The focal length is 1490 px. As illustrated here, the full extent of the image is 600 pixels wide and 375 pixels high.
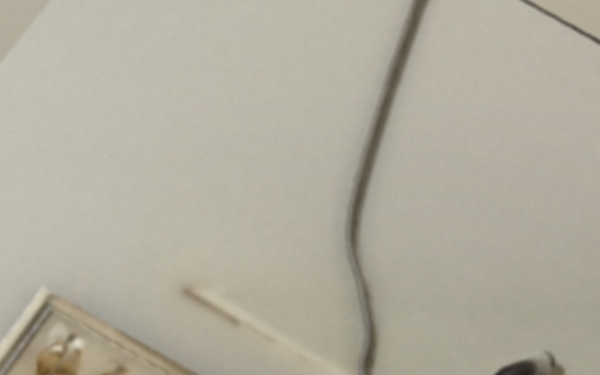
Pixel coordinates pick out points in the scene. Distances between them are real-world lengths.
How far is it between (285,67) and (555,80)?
0.11 metres

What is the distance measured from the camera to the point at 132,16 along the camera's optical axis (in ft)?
2.10

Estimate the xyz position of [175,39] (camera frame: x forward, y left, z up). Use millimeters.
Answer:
(634, 52, 62)

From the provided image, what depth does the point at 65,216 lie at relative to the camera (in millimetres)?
606

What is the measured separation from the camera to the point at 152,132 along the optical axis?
2.030 feet

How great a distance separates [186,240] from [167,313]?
0.03 m

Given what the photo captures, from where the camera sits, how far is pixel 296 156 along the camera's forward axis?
61.3 cm

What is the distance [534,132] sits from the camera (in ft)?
2.01

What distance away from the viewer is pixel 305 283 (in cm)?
59.2

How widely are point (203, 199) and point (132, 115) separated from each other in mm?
48

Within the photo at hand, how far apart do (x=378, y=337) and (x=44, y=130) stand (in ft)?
0.54

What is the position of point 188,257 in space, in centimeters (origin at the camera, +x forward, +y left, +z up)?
(59.8, 4.4, -2.8)

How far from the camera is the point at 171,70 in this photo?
629mm

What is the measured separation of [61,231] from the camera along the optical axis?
604 mm

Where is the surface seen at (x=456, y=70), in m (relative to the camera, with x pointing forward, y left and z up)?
(0.625, -0.066, 0.049)

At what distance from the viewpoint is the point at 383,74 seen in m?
0.63
